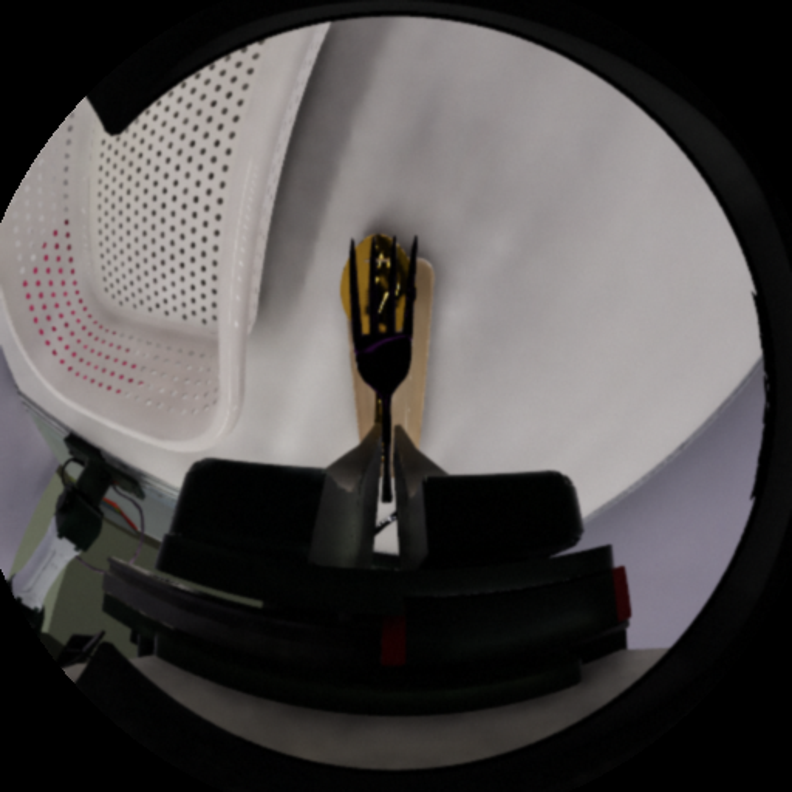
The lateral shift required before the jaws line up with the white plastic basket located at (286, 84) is 1 in to the left.
